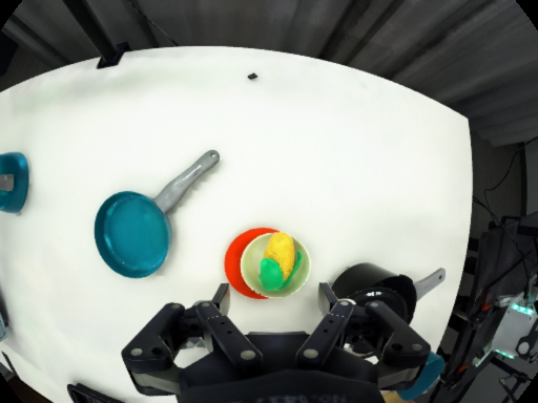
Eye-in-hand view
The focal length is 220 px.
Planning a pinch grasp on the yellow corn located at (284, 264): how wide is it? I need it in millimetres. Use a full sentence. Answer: The width across the yellow corn located at (284, 264) works out to 43mm.
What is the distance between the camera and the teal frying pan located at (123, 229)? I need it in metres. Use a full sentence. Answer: From where the picture was taken, the teal frying pan located at (123, 229) is about 0.256m away.
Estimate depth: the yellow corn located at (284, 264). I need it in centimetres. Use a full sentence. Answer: The distance from the camera to the yellow corn located at (284, 264) is 23.0cm.
